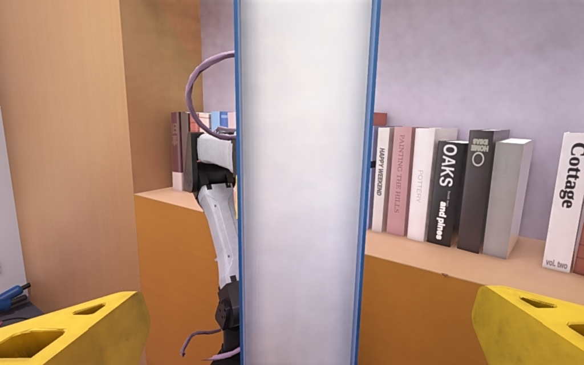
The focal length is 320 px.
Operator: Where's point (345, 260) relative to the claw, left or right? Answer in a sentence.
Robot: Relative to the end effector, point (345, 260) falls on the right.
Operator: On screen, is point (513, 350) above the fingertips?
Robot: No.
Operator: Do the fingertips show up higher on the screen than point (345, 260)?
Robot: No.
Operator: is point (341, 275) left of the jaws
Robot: no
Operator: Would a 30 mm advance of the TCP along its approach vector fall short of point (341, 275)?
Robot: no
